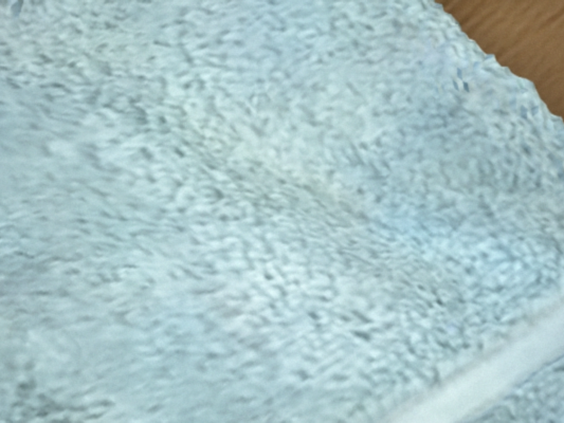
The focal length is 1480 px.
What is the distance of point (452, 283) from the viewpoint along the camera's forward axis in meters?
0.304

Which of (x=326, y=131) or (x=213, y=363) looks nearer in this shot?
(x=213, y=363)

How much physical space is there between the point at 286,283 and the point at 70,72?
7.2 centimetres

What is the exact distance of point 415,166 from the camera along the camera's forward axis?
32.1cm

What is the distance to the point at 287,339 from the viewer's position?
0.936 feet

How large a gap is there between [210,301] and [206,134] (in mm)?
47

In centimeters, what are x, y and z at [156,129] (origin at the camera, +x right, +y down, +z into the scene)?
(-2.7, -1.8, 31.8)

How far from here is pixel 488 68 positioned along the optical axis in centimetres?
32.8

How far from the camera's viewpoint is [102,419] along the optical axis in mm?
279

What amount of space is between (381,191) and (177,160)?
1.76 inches

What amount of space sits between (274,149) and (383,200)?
0.026 meters

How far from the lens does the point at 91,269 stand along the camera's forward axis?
294mm

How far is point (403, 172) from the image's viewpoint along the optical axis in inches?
12.63

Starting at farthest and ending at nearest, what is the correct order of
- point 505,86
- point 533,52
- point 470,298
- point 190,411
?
point 533,52
point 505,86
point 470,298
point 190,411

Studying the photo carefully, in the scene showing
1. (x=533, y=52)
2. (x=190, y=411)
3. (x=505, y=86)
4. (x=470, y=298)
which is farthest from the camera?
(x=533, y=52)

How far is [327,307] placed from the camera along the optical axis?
292mm

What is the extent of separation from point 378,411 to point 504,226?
0.178ft

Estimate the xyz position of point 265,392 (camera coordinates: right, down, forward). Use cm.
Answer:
(-0.3, 3.4, 28.0)

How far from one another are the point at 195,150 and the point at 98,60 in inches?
1.29

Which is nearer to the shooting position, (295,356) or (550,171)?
(295,356)

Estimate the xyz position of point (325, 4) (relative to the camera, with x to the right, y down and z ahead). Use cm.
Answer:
(1.0, -4.7, 33.8)

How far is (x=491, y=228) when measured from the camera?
12.18 inches

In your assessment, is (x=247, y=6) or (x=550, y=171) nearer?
(x=550, y=171)
